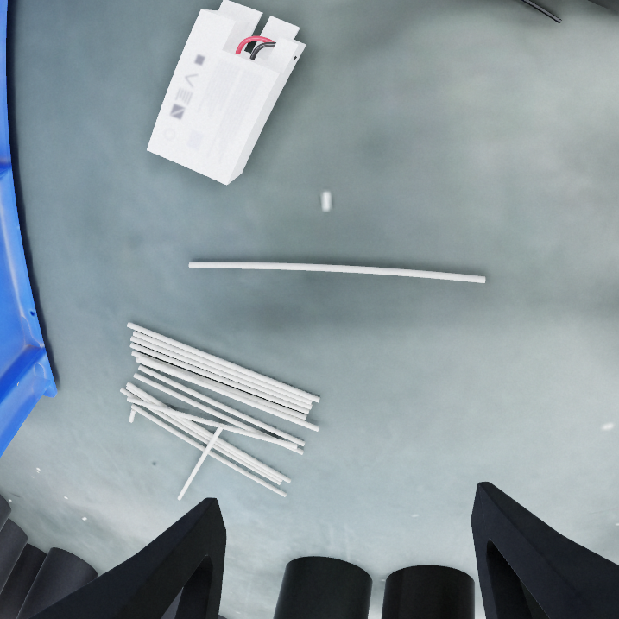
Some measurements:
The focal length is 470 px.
Q1. What's nearer the camera in this picture, the surface at column 282, row 363 or the white box seen at column 205, row 139?
1) the white box seen at column 205, row 139
2) the surface at column 282, row 363
A1. 1

Q2. What's nearer the camera in this picture, the black container seen at column 315, row 614 or the surface at column 217, row 83?
1) the black container seen at column 315, row 614
2) the surface at column 217, row 83
A2. 2

Q3. What's nearer the camera in this picture, the surface at column 254, row 9 or the surface at column 528, row 363?
1) the surface at column 528, row 363
2) the surface at column 254, row 9
A3. 2

Q4. What's nearer the camera in this picture, the surface at column 270, row 353 or the surface at column 114, row 144?
1) the surface at column 270, row 353
2) the surface at column 114, row 144
A4. 2

Q5. For this image, determine the depth of the surface at column 334, row 129.
1) 72 millimetres
2) 208 millimetres
3) 42 millimetres
4) 122 millimetres
A5. 2

